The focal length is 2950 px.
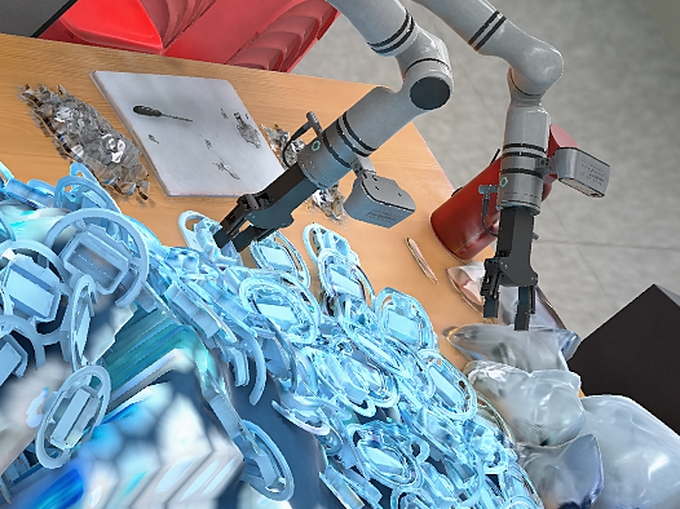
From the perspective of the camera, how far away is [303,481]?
3101mm

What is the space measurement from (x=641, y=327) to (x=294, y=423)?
1955 mm

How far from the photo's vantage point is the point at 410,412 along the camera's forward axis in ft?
11.281

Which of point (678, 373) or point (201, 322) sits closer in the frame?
point (201, 322)

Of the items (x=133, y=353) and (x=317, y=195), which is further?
(x=317, y=195)

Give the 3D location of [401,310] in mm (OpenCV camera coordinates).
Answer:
(78, 72, 3751)

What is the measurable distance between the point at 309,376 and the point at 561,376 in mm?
607

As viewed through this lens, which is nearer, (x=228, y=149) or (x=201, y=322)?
(x=201, y=322)

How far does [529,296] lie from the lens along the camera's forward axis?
148.17 inches

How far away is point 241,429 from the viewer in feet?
9.433

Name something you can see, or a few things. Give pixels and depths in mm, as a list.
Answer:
- light blue housing (203, 317): 2907 mm

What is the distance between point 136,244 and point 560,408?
1.061 m

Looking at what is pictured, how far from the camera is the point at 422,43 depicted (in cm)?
338.2

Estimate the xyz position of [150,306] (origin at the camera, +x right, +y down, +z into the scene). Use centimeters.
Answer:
(-18.4, 5.1, 286.5)

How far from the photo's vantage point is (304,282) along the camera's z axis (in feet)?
11.871

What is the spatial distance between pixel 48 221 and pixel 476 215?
1237 millimetres

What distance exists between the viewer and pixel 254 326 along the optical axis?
3.126m

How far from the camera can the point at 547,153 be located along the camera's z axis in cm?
397.1
